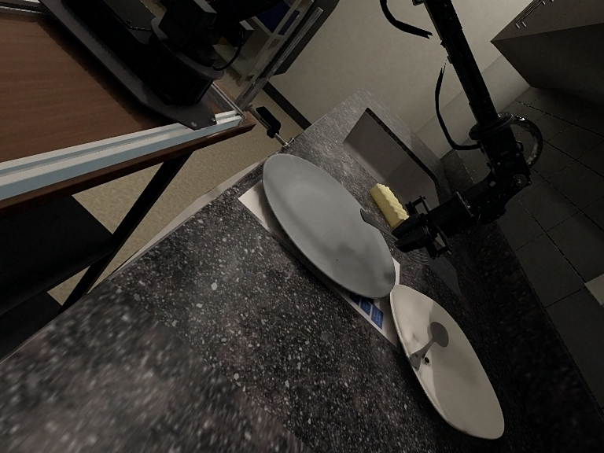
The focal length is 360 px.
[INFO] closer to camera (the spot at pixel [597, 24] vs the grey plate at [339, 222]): The grey plate at [339, 222].
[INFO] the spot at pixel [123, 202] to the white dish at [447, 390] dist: 144.2 cm.
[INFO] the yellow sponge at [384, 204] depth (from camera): 76.4 cm.
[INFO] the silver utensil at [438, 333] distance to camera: 55.9 cm.
